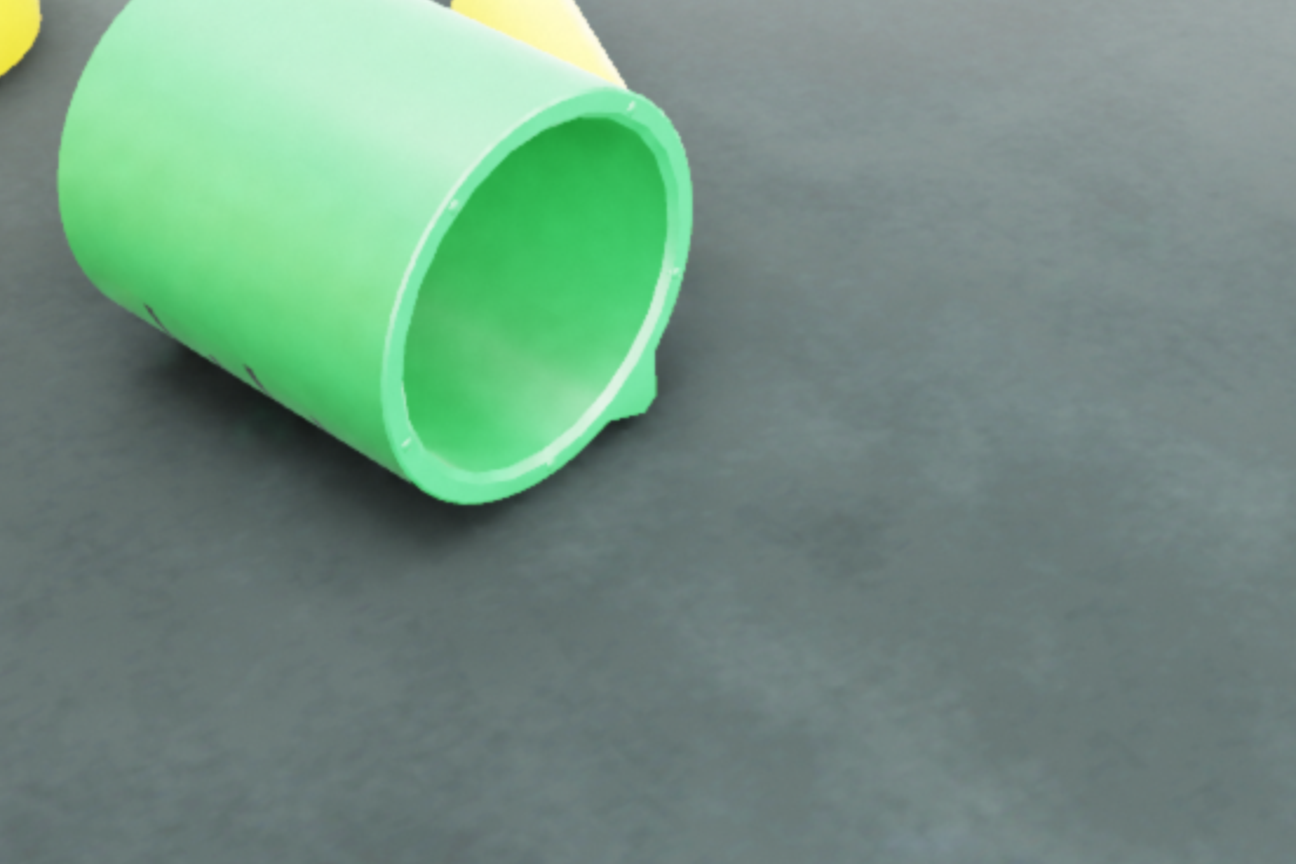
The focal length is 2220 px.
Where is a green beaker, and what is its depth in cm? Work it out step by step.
Location: (491, 320)
Opposite edges: (77, 88), (654, 348)
Size in the image = sqrt((654 - 77)^2 + (348 - 88)^2) = 633 px
True size ≈ 5.8 cm
Distance = focal length * true size / size in the image = 2220 * 5.8 / 633 = 20.3 cm
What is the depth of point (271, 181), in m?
0.19
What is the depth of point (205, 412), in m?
0.22
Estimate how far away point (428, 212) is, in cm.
18.1
